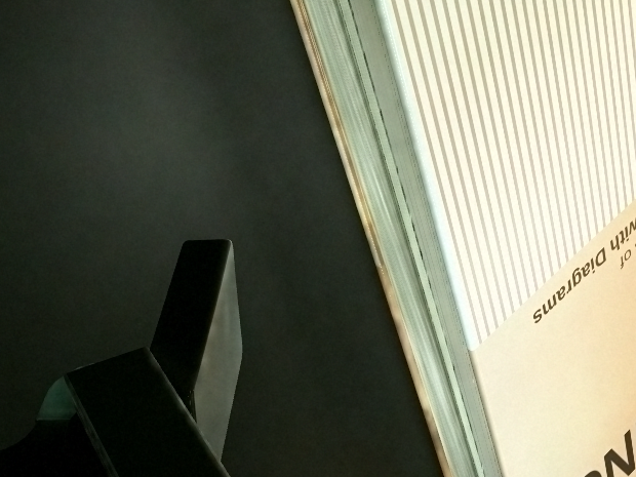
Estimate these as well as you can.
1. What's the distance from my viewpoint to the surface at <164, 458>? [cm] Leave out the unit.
10.7
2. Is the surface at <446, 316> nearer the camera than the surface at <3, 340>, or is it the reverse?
surface at <3, 340>
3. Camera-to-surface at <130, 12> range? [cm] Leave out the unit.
22.3
